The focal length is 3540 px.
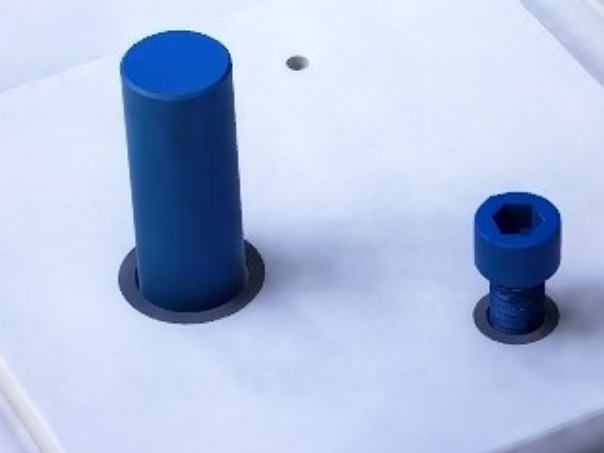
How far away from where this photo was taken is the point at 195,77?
0.50 meters

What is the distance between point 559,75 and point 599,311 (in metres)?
0.06

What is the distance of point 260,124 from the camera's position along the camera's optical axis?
0.56 meters

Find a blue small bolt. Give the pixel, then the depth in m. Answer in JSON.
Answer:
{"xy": [521, 238], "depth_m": 0.507}

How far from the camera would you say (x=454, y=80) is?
56.5cm

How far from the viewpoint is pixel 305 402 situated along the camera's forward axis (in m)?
0.51

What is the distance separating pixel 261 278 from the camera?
0.53 m

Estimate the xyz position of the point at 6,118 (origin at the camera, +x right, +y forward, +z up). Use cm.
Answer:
(-4.7, 56.2, 1.7)

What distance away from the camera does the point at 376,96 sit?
0.56 meters

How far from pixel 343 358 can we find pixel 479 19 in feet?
0.27

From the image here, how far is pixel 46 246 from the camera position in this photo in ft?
1.76

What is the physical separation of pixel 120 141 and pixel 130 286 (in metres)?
0.03

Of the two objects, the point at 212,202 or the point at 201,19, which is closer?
the point at 212,202

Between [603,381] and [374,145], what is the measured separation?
63 mm

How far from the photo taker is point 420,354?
517 millimetres

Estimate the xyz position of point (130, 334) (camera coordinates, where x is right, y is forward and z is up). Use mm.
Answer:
(-25, 522, -16)
